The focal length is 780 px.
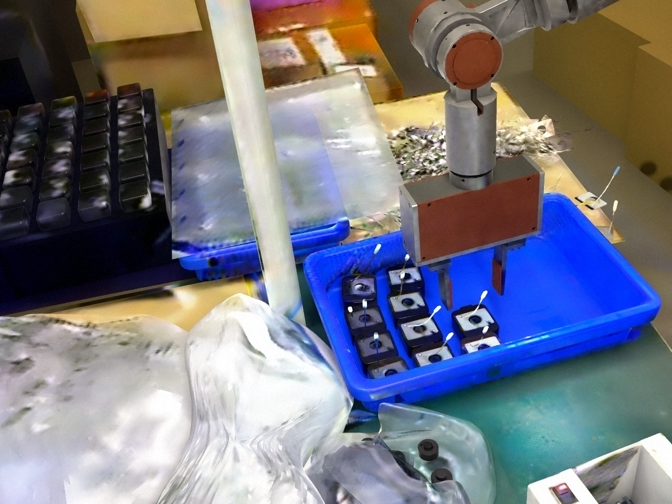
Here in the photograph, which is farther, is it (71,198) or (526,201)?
(71,198)

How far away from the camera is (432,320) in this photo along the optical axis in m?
0.958

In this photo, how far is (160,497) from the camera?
74.4cm

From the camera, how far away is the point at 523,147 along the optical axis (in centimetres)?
123.6

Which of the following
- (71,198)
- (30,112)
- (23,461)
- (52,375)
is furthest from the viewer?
(30,112)

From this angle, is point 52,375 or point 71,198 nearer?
point 52,375

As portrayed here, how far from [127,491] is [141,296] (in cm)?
38.4

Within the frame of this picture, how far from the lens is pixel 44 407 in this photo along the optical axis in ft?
2.778

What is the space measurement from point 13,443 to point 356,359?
394 mm

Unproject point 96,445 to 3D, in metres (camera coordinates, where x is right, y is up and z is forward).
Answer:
(-0.247, -0.200, 0.807)

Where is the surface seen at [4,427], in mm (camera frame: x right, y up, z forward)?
(-355, -188, 839)

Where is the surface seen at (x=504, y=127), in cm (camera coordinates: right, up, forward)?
(27.1, 20.0, 125.9)

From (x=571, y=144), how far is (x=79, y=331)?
81.8 cm

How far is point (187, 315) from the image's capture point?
3.482 ft

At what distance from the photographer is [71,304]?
111.4 cm

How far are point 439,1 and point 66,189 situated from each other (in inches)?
24.67

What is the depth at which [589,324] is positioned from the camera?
2.885 feet

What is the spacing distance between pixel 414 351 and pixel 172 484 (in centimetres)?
32.0

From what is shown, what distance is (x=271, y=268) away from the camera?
945 millimetres

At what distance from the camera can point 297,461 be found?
2.556 feet

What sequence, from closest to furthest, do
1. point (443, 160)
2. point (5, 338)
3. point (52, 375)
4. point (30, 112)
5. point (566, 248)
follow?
point (52, 375) < point (5, 338) < point (566, 248) < point (443, 160) < point (30, 112)

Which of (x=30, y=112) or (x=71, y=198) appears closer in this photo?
(x=71, y=198)

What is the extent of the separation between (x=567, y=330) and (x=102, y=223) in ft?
2.105
